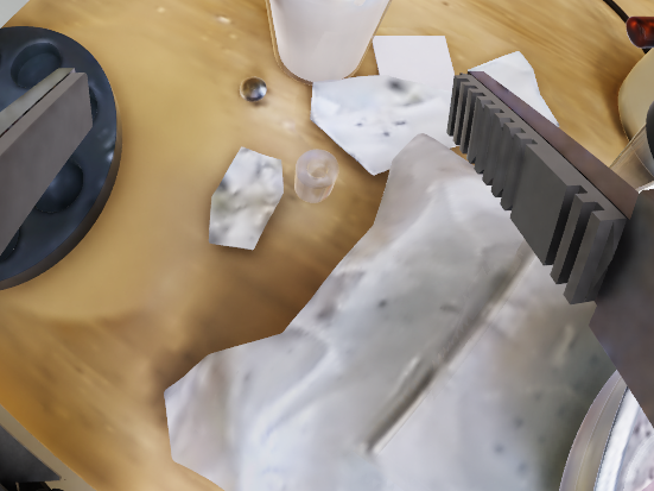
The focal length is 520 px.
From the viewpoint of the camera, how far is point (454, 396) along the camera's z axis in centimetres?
15.1

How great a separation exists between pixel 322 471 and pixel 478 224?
0.10 metres

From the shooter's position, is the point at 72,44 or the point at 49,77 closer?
the point at 49,77

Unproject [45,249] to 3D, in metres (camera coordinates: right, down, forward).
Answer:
(-0.153, 0.008, 0.261)

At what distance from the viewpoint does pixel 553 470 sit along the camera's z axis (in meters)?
0.15

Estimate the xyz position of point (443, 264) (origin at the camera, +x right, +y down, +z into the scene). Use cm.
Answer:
(4.0, 0.7, 17.8)

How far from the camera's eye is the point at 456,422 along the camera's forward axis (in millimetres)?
149

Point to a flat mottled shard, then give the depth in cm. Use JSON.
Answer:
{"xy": [241, 199], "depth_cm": 29.0}

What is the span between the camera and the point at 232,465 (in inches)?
8.03

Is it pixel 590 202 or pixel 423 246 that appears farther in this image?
pixel 423 246

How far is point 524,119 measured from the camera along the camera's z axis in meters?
0.08

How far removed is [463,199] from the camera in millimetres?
209

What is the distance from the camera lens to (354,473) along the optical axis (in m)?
0.15

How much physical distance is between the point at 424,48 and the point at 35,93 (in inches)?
12.20

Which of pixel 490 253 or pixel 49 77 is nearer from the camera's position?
pixel 49 77

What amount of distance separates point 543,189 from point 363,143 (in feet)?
0.80

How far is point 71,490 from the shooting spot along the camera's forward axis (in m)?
0.82

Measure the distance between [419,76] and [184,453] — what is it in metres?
0.27
